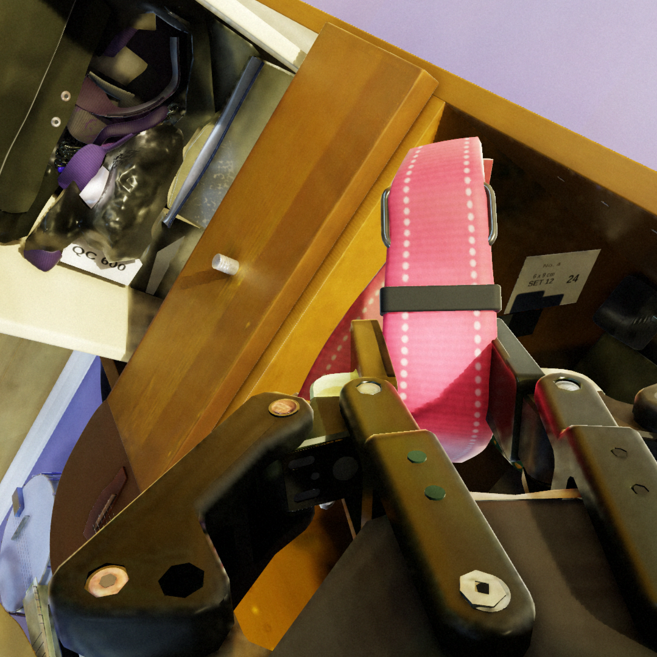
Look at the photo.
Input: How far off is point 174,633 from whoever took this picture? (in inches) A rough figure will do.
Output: Looks like 3 in.
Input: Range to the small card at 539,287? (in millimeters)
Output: It's 516 mm away.
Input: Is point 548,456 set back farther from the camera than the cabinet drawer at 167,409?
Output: Nope.
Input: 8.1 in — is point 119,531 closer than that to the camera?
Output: Yep.
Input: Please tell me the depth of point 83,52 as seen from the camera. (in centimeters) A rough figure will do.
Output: Around 52 cm.
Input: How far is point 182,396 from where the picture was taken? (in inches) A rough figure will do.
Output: Estimated at 18 in.
